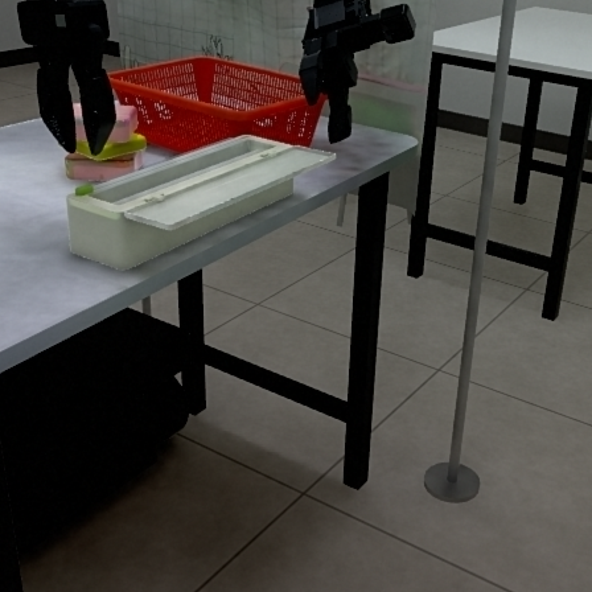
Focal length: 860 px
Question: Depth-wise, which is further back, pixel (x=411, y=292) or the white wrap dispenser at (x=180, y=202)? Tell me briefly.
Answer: Probably pixel (x=411, y=292).

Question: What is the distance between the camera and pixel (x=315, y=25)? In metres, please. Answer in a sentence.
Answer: Its depth is about 1.3 metres.

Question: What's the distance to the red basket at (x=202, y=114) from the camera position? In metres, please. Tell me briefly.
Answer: Roughly 1.3 metres.

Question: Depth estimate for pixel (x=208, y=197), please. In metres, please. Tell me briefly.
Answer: 1.0 metres, roughly.

